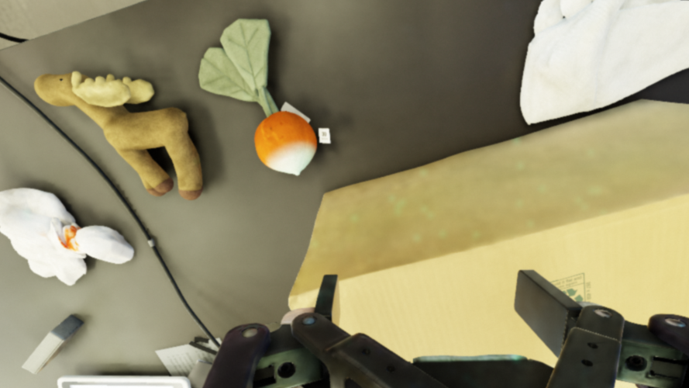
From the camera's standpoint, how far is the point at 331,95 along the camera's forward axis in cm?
48.1

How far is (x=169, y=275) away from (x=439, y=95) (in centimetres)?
52.8

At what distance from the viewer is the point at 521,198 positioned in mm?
310

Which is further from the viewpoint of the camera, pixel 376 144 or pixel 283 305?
pixel 283 305

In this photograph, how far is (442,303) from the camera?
280mm

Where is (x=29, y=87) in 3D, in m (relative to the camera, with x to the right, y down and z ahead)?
(-0.440, -0.144, 0.507)

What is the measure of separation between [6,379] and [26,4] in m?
1.12

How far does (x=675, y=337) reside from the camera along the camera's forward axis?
9.2cm

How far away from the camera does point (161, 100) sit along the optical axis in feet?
1.64

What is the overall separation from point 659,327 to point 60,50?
0.66 meters

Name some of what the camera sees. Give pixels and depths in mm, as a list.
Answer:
- white cloth (646, 46): 412 mm
- white plush toy (65, 249): 538 mm
- brown plush toy (78, 90): 440 mm

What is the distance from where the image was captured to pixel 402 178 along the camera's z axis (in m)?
0.48

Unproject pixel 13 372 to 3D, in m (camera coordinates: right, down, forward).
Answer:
(-0.705, 0.388, 0.712)

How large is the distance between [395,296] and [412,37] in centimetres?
33.9

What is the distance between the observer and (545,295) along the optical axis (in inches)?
4.99

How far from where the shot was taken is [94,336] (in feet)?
2.17

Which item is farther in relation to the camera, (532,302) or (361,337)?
(532,302)

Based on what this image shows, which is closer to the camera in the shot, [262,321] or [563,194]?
[563,194]
